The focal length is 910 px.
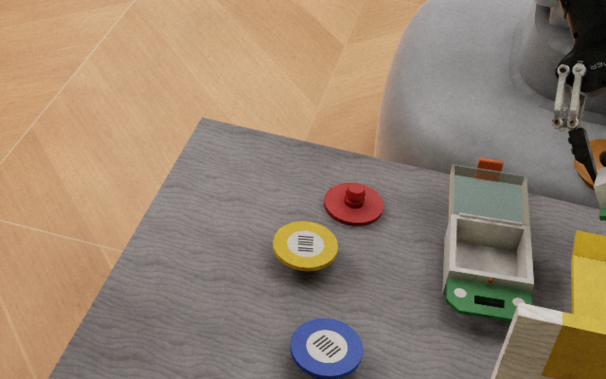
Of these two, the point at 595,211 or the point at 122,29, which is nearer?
the point at 595,211

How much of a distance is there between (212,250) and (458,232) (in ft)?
0.776

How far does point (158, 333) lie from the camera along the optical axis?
773 mm

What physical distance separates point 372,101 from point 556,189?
21.97 inches

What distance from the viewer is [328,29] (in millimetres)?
1663

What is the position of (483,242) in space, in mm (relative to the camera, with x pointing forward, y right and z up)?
(879, 174, -51)

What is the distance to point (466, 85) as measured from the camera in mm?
1102

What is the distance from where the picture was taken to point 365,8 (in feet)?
5.686

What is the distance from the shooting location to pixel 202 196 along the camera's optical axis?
90.5cm

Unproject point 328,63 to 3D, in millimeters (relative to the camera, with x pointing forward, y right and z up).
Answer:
(1581, 44, 220)

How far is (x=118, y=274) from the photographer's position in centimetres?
81.8

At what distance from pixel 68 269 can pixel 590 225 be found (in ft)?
2.124

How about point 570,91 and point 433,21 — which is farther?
point 433,21

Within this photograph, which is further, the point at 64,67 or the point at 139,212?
the point at 64,67

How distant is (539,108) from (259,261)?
423 mm

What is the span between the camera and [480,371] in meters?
0.771

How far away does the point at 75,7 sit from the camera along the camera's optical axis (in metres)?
1.646
